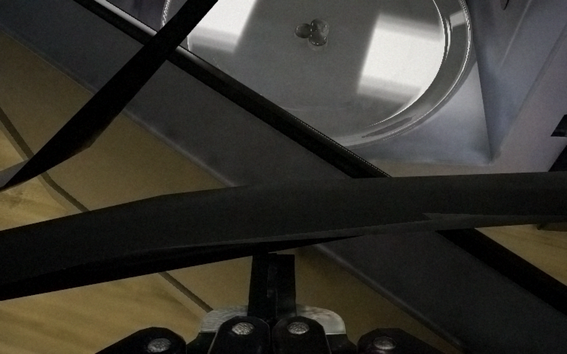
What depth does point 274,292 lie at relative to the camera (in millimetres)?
154

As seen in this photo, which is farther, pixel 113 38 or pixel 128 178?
pixel 128 178

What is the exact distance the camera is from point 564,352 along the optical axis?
147 millimetres

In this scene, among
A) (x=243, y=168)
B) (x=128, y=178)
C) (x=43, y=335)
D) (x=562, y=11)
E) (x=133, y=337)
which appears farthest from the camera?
(x=43, y=335)

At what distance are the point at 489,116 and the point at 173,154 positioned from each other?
298 mm

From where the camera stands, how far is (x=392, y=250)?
161 mm

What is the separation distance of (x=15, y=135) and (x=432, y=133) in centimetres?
27.3

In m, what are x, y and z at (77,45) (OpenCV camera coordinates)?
(-0.069, -0.044, 0.199)

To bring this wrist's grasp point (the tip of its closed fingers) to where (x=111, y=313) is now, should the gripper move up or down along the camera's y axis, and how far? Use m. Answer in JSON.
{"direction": "down", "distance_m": 0.062}

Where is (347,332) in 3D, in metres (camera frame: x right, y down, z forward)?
(0.022, 0.054, 0.208)

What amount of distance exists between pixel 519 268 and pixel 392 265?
33 mm

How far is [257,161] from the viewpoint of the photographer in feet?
0.58

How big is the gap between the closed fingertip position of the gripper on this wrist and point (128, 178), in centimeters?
10.0

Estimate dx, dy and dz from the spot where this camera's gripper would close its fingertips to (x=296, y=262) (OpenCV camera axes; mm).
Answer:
(7, -6, 1)

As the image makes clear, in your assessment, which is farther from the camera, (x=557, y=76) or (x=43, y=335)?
(x=43, y=335)

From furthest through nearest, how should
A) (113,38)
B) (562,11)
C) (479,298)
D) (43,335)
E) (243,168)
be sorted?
(43,335) > (562,11) > (113,38) > (243,168) > (479,298)

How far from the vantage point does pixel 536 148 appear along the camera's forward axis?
39.0 centimetres

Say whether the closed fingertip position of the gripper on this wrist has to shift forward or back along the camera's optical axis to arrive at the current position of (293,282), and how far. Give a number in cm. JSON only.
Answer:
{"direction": "back", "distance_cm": 2.1}

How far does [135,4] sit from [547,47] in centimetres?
32.4

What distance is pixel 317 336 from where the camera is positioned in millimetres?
131

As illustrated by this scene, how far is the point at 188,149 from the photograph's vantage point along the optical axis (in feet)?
0.58

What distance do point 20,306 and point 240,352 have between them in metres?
0.34

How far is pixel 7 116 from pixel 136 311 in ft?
0.52

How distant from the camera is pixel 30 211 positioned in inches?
17.85

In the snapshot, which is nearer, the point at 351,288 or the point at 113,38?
the point at 351,288

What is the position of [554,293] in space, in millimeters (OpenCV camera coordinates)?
(70, 30, 154)

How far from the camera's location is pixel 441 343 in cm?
15.4
